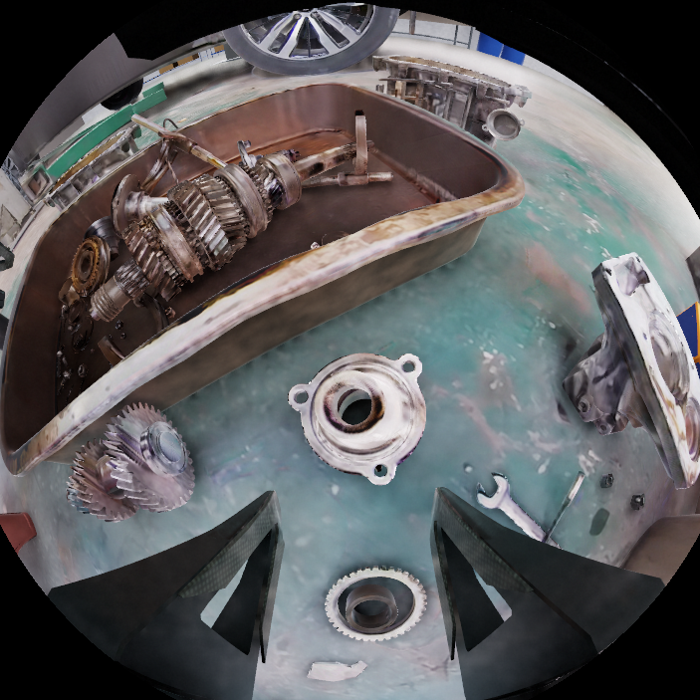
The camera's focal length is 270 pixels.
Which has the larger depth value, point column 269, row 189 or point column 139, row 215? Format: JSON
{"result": "point column 139, row 215"}
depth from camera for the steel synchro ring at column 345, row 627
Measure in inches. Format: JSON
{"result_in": 5.4}
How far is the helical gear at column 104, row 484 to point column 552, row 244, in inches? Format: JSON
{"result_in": 22.4}
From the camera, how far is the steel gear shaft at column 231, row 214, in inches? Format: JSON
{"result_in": 8.4}
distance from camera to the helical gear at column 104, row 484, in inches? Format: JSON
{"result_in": 5.3}
